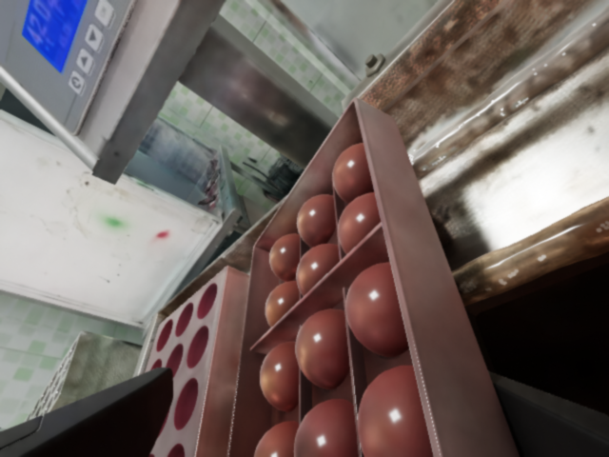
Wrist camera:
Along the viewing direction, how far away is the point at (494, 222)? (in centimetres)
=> 17.8
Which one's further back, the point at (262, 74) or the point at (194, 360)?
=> point at (262, 74)
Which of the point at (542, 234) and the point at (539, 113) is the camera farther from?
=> point at (539, 113)
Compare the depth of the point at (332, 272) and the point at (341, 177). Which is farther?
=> point at (341, 177)
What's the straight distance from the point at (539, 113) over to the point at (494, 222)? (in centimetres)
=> 6.3
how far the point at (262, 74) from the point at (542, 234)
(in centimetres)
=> 27.8
